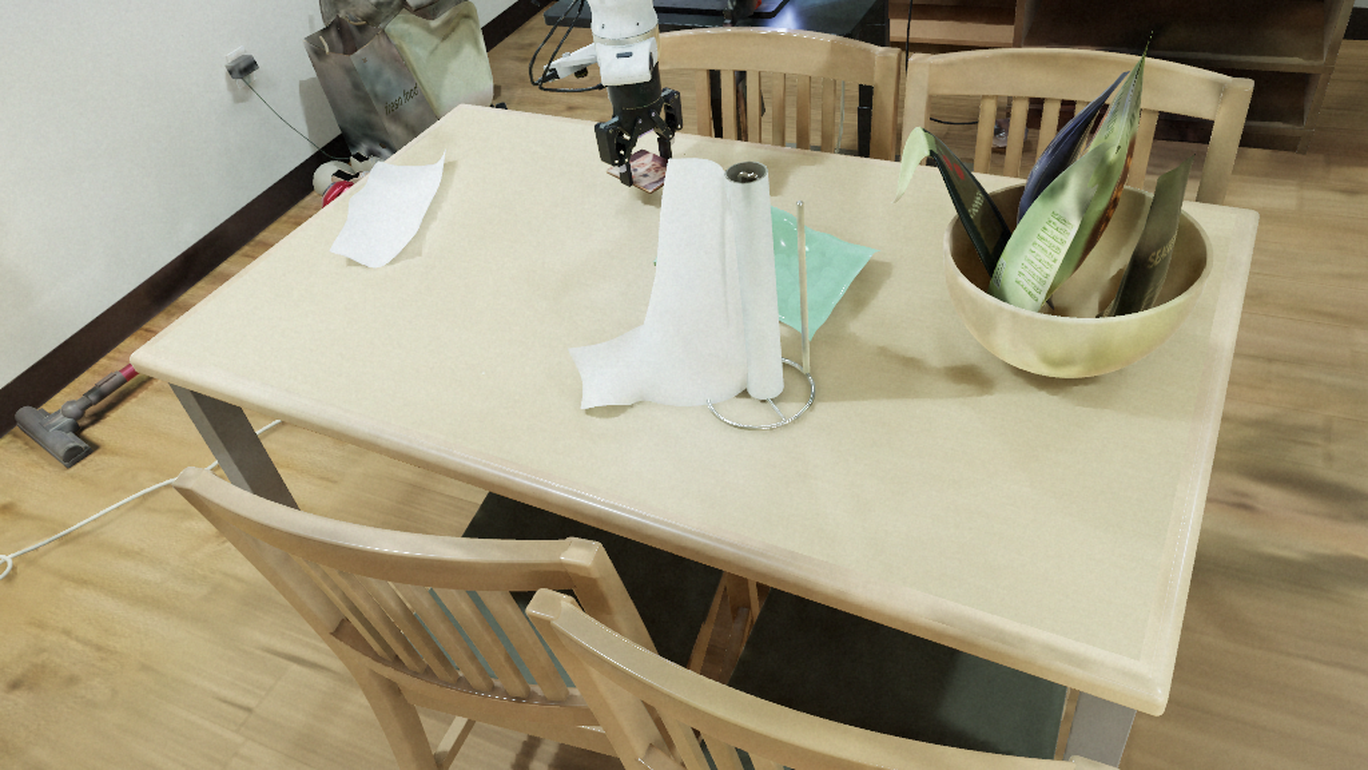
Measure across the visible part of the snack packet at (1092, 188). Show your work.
Actual span ≈ 6.4 cm
Opposite edges: (1066, 169), (1116, 206)
Span in the image = √((1116 − 1066)² + (206 − 169)²) = 62 px
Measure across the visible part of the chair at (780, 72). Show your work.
Actual span ≈ 18.1 cm
Opposite edges: (772, 137), (786, 28)
Span in the image = √((786 − 772)² + (137 − 28)²) = 110 px
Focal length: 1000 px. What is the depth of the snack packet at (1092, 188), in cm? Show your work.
Distance from the camera = focal length × actual span / span in the image = 1000 × 6.4 / 62 = 103.2 cm
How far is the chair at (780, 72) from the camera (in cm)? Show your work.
Distance from the camera = focal length × actual span / span in the image = 1000 × 18.1 / 110 = 164.5 cm
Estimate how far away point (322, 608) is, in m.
1.192
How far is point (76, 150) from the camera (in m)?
2.546
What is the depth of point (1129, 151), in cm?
96.8
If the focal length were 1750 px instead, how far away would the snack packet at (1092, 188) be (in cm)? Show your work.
Distance from the camera = focal length × actual span / span in the image = 1750 × 6.4 / 62 = 180.6 cm
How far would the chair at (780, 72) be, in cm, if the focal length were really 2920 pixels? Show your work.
Distance from the camera = focal length × actual span / span in the image = 2920 × 18.1 / 110 = 480.5 cm
